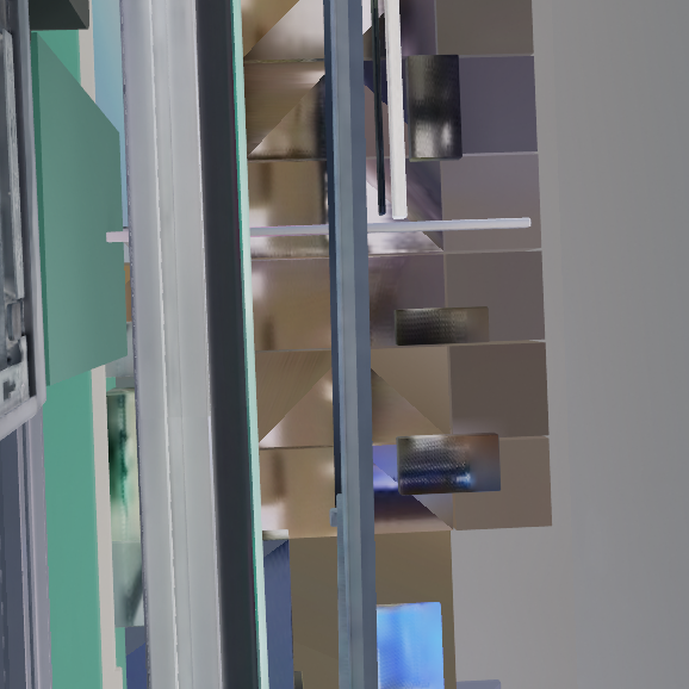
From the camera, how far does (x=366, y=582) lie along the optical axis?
6.0 cm

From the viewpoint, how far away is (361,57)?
0.058m

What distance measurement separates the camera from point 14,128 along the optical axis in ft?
1.366

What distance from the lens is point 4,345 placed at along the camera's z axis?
417mm

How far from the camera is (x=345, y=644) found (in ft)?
0.760

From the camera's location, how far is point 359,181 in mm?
59

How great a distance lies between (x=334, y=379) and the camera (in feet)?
1.354

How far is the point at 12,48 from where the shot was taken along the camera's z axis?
0.418 m
